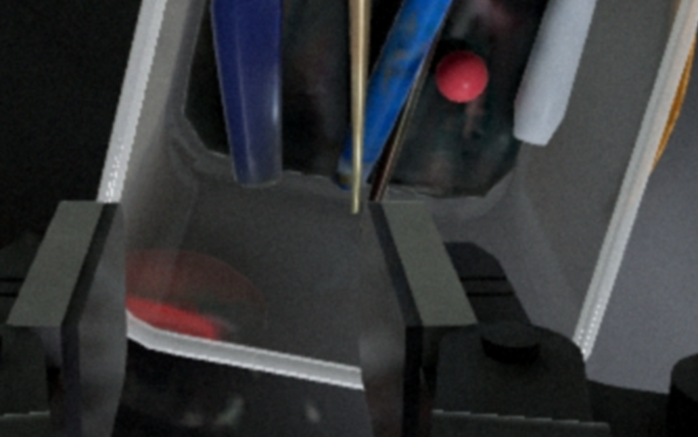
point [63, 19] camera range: 0.253 meters
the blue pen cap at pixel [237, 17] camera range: 0.227 meters
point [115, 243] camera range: 0.151 meters
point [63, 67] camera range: 0.256 meters
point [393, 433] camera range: 0.134 meters
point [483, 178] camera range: 0.250 meters
